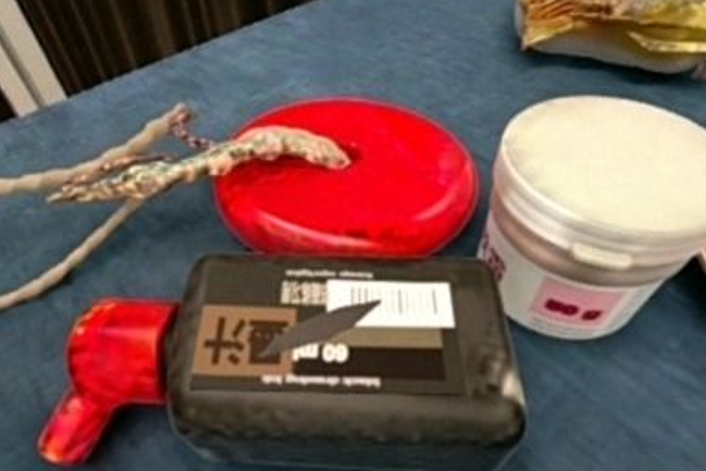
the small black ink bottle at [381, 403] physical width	4.7 cm
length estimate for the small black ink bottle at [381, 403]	8.0 cm
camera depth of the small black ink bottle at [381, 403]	8.7 cm
